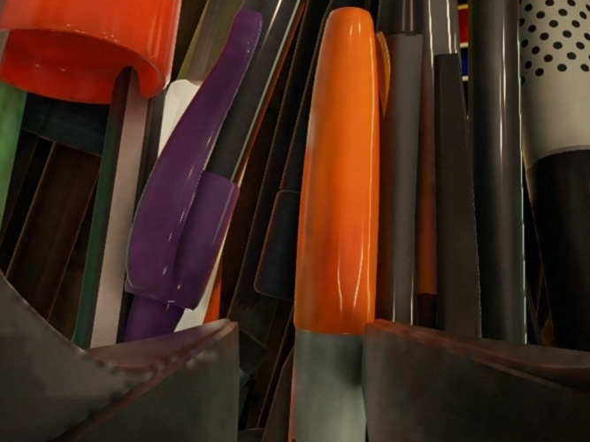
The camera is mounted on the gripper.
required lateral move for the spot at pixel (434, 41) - right
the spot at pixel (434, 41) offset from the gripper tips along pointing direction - 0.03 m
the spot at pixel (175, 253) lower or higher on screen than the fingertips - higher
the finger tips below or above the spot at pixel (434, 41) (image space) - below
